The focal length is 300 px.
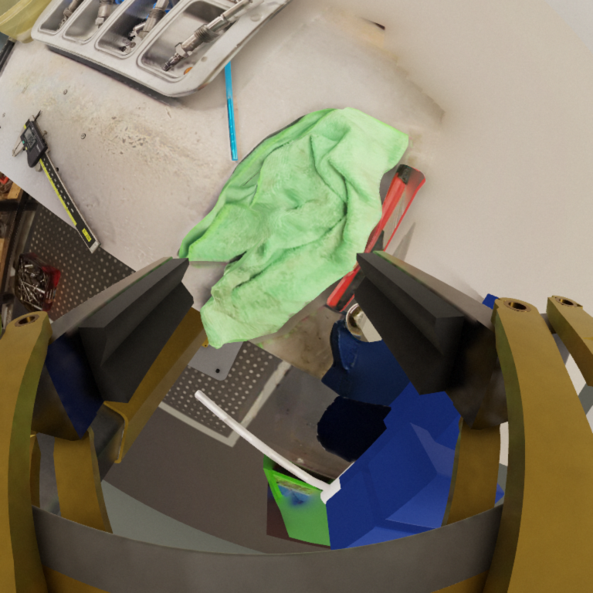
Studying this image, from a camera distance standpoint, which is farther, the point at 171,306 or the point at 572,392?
the point at 171,306

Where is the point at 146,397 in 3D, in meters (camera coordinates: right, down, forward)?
(-0.302, 0.203, 0.518)

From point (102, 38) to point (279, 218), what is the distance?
30.0cm

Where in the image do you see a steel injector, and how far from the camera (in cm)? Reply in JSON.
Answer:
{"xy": [215, 27], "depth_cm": 18.8}

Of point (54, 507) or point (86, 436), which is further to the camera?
point (54, 507)

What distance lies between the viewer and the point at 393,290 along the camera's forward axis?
8.0cm

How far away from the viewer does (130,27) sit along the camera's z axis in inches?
7.80

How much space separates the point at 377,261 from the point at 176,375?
817 millimetres

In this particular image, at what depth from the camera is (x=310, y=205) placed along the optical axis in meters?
0.248

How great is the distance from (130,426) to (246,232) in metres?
0.448

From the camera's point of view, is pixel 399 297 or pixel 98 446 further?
pixel 98 446

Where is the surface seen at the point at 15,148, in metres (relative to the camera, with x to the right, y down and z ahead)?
(-0.380, -0.200, 0.231)

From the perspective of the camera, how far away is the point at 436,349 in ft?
0.209

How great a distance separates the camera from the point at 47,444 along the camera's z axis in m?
0.287

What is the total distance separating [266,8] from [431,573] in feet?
1.124

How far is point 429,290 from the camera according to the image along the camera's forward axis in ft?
0.238

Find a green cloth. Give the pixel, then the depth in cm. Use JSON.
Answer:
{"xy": [302, 191], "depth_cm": 24.3}

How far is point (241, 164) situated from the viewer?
9.87 inches

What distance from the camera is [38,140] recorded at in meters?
0.226
